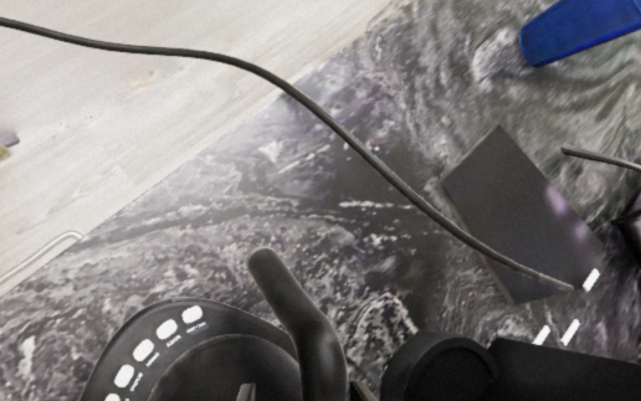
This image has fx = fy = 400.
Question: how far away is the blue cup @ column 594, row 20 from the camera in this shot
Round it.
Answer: About 48 cm.

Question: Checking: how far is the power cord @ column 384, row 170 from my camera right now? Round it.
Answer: About 35 cm.

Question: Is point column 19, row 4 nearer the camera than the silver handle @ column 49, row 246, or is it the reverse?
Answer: The silver handle @ column 49, row 246.

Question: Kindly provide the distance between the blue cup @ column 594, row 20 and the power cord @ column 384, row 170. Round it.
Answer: About 31 cm.

